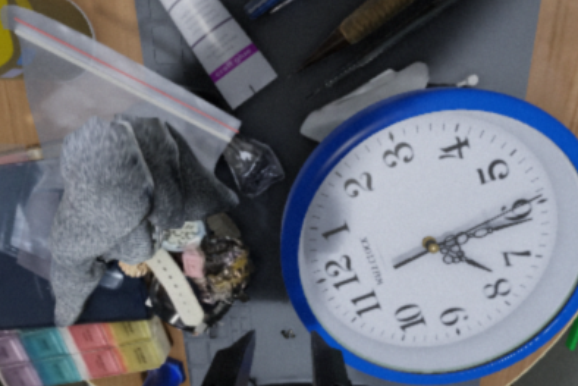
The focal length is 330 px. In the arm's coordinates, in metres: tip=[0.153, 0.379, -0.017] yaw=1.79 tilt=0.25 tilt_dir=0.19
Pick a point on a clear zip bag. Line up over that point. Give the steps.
Clear zip bag: pixel (79, 88)
Going straight down, the gripper lands at: (288, 265)
Offset right in the image ≈ -0.122 m
Offset up in the image ≈ 0.129 m
Image right, in the arm's axes = (cos(yaw), sin(yaw)) = (cos(1.79), sin(1.79)) = (-0.217, 0.976)
Image up, in the arm's axes = (-sin(yaw), cos(yaw)) = (-0.976, -0.217)
Move = offset right × image right + offset up × image up = -0.122 × (-0.217, 0.976) + 0.129 × (-0.976, -0.217) = (-0.099, -0.147) m
Goal = tip + move = (0.153, 0.379) + (-0.099, -0.147) = (0.054, 0.232) m
Distance to move = √((-0.099)² + (-0.147)²) = 0.177 m
Lined up to begin with (within 0.02 m)? 0.177 ≥ 0.02, so no
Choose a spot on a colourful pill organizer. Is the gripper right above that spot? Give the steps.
Colourful pill organizer: pixel (13, 357)
Going straight down, the gripper lands at: (288, 265)
Offset right in the image ≈ -0.252 m
Offset up in the image ≈ -0.108 m
Image right, in the arm's axes = (cos(yaw), sin(yaw)) = (cos(1.79), sin(1.79)) = (-0.217, 0.976)
Image up, in the arm's axes = (-sin(yaw), cos(yaw)) = (-0.976, -0.217)
Move = offset right × image right + offset up × image up = -0.252 × (-0.217, 0.976) + (-0.108) × (-0.976, -0.217) = (0.160, -0.223) m
Goal = tip + move = (0.153, 0.379) + (0.160, -0.223) = (0.313, 0.156) m
Distance to move = √(0.160² + (-0.223)²) = 0.274 m
Lined up (within 0.02 m)? 0.274 ≥ 0.02, so no
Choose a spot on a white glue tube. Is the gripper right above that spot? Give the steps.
White glue tube: pixel (241, 75)
Going straight down, the gripper lands at: (288, 265)
Offset right in the image ≈ -0.036 m
Offset up in the image ≈ 0.138 m
Image right, in the arm's axes = (cos(yaw), sin(yaw)) = (cos(1.79), sin(1.79)) = (-0.217, 0.976)
Image up, in the arm's axes = (-sin(yaw), cos(yaw)) = (-0.976, -0.217)
Move = offset right × image right + offset up × image up = -0.036 × (-0.217, 0.976) + 0.138 × (-0.976, -0.217) = (-0.127, -0.065) m
Goal = tip + move = (0.153, 0.379) + (-0.127, -0.065) = (0.026, 0.314) m
Distance to move = √((-0.127)² + (-0.065)²) = 0.143 m
Lined up (within 0.02 m)? 0.143 ≥ 0.02, so no
